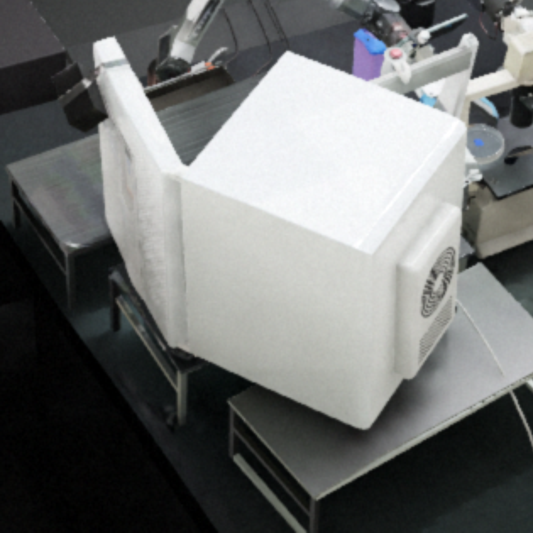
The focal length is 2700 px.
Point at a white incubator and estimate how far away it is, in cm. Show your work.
Position in the image: (340, 305)
Endpoints: (101, 151), (456, 292)
Size in the image = √((456 - 101)² + (292 - 151)²) = 382 px
Physical size ≈ 65.6 cm
Depth = focal length · physical size / size in the image = 2700 · 65.6 / 382 = 463.7 cm
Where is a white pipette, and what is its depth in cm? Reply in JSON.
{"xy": [395, 60], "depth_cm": 463.6}
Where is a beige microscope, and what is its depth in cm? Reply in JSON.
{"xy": [532, 207], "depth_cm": 507.2}
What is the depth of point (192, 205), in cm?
433.6
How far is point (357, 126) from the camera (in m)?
4.392
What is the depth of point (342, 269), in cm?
425.5
